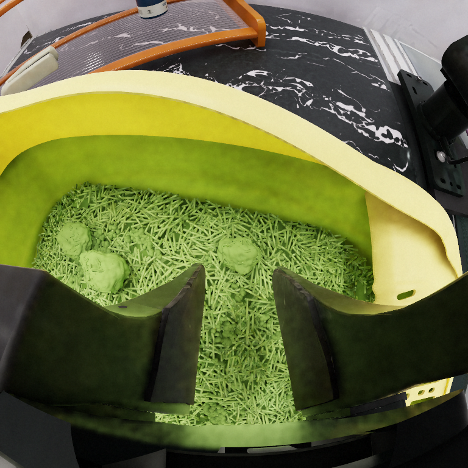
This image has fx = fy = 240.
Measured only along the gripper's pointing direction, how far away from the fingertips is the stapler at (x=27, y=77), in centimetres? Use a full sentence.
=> Along the tool axis, the stapler at (x=27, y=77) sits beyond the tool tip by 21.5 centimetres.
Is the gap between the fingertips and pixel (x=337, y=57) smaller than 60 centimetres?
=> yes
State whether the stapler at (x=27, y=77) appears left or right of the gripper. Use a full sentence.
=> In this image, the stapler at (x=27, y=77) sits on the gripper's left.
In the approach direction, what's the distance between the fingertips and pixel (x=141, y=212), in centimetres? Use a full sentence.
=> In the gripper's forward direction, the gap from the tips to pixel (x=141, y=212) measures 5.5 centimetres.
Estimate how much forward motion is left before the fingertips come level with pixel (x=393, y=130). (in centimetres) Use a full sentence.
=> Along the gripper's pointing direction, pixel (x=393, y=130) lies ahead of the fingertips by 17.4 centimetres.
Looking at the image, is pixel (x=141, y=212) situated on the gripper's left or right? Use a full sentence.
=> Compared with the jaws, pixel (x=141, y=212) is off to the left.
